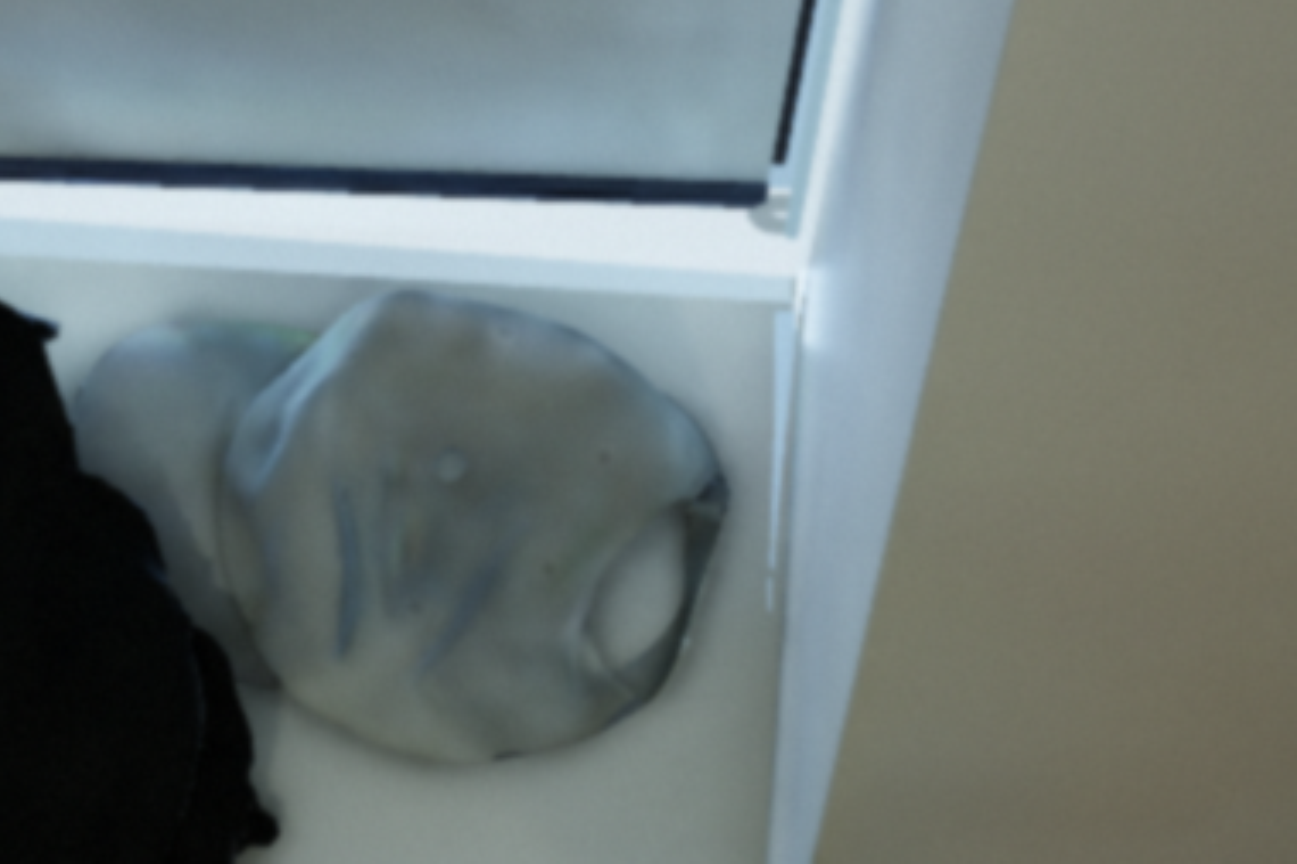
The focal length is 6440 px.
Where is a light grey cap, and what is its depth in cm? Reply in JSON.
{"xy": [397, 466], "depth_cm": 272.1}
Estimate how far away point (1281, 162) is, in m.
1.70
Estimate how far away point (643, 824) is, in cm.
274.0
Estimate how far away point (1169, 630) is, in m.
2.05
